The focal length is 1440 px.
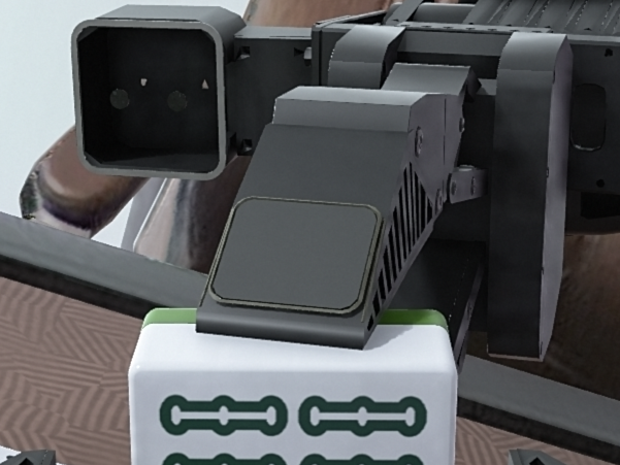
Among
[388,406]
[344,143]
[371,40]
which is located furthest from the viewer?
[371,40]

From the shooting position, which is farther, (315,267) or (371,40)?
(371,40)

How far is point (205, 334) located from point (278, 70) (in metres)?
0.206

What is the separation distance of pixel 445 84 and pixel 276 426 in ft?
0.420

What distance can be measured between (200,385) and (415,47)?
0.548 feet

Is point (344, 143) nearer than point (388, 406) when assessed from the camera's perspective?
No

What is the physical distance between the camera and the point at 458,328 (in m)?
0.319

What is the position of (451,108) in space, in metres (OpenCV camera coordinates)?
(0.028, -0.025, 0.290)

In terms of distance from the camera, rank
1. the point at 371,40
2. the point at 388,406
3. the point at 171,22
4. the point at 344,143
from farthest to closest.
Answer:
the point at 171,22 → the point at 371,40 → the point at 344,143 → the point at 388,406

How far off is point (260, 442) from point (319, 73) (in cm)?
21.0

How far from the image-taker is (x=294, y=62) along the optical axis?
16.55 inches

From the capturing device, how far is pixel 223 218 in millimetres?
1305

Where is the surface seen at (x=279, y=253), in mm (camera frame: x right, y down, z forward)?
(-5, 3, 230)

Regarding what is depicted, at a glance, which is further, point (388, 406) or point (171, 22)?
point (171, 22)

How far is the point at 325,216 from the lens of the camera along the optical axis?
233 millimetres

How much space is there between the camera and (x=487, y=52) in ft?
1.170

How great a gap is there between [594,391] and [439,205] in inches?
41.01

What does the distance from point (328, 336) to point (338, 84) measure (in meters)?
0.136

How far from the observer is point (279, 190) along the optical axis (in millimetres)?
240

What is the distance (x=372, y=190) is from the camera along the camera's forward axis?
0.237 m

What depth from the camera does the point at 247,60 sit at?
42.3 cm

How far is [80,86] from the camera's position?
0.429 metres

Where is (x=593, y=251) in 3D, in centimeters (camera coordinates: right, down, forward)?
(25.2, 1.6, 127.8)
